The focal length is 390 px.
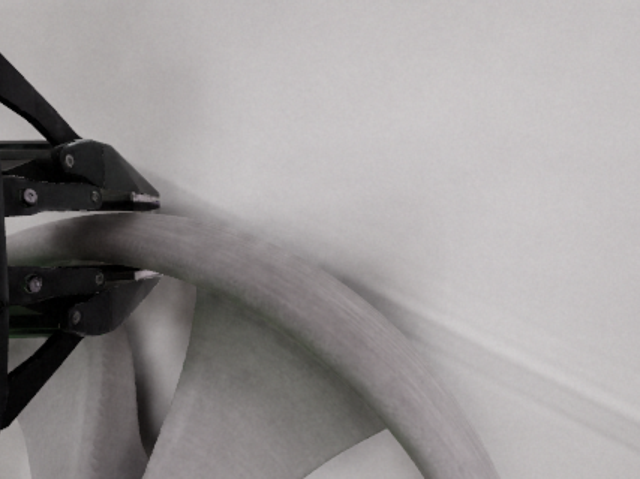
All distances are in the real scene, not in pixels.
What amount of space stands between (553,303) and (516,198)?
3.8 centimetres

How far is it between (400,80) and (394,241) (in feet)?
0.188

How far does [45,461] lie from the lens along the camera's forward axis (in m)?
0.158

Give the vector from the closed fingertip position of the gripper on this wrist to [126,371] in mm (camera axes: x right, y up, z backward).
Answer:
(-7, -60, -10)

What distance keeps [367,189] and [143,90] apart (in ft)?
0.341

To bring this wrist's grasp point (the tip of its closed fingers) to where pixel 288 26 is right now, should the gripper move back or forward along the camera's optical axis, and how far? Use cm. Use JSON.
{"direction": "back", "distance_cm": 1.8}

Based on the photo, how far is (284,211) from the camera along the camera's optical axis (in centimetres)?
15.4

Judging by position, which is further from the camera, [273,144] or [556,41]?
[273,144]

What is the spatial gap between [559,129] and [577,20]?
0.033m

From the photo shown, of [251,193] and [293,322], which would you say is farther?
[251,193]

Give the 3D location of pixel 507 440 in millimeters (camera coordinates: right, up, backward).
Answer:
(69, -74, -143)

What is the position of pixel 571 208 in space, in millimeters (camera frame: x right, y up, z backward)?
(83, 10, -127)

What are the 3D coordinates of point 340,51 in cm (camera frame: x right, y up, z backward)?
(0.8, 6.8, -13.9)

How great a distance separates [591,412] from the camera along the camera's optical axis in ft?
0.440

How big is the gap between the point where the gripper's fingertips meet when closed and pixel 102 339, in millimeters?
46

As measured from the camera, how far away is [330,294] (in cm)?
11.9

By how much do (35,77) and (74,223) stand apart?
3.74 inches

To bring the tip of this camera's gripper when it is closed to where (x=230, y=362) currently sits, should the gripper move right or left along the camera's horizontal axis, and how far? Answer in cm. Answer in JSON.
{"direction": "right", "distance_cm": 4.5}

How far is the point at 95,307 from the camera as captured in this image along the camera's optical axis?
11.1 cm

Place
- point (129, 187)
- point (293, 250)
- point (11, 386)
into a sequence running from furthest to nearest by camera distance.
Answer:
point (293, 250) > point (129, 187) > point (11, 386)

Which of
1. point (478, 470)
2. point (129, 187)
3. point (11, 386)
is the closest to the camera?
point (11, 386)

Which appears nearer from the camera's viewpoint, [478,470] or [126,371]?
[478,470]

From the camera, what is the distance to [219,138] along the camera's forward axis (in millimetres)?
156

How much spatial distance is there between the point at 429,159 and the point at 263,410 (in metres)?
0.110

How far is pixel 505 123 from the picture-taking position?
0.422 feet

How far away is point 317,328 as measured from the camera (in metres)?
0.107

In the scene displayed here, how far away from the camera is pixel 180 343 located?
0.575 feet
